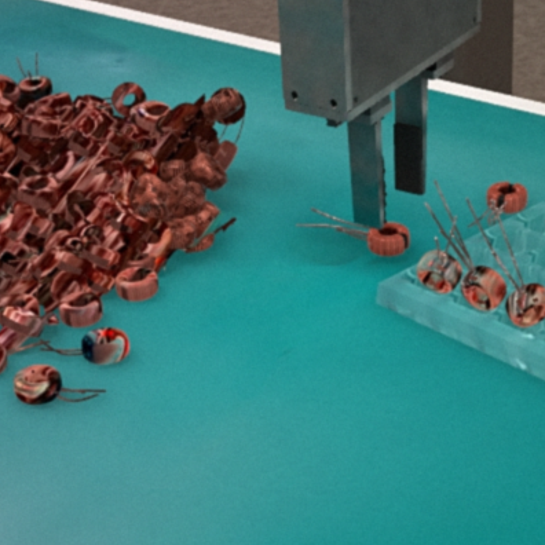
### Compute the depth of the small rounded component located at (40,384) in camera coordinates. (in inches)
Around 34.6 inches

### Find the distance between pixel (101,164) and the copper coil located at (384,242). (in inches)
Around 7.8 inches

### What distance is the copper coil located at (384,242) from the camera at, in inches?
Around 39.6 inches

